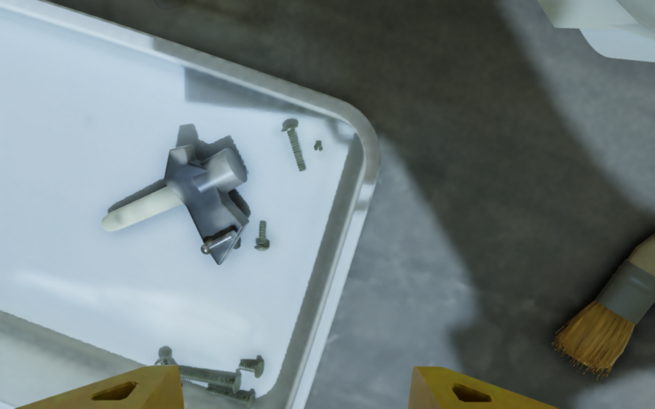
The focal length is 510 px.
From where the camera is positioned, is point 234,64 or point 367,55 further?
point 367,55

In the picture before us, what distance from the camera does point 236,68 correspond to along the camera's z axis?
17.6 centimetres

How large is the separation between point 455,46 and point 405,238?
8.1 centimetres

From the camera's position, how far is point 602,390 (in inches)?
8.52

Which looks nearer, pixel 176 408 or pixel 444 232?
pixel 176 408

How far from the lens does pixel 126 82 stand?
0.222m

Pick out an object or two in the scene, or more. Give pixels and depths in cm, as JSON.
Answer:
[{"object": "grey fixture", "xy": [215, 179], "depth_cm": 20.7}, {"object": "small bristle brush", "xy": [616, 308], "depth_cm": 20.0}, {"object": "long screw", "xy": [290, 126], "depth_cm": 20.7}]

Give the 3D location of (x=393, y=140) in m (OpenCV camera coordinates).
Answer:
(0.027, -0.027, 0.211)

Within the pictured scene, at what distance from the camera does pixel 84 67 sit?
0.734ft

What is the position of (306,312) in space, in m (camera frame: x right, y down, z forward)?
(-0.009, 0.049, 0.229)

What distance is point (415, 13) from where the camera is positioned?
0.656ft

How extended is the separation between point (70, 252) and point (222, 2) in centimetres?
13.7

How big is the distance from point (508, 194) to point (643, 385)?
0.100 m

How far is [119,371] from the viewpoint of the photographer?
0.250 meters

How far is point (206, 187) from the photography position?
20.7 cm

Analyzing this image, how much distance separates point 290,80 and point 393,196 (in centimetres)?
6.6

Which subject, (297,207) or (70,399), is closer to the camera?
(70,399)

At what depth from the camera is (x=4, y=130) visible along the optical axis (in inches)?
9.28
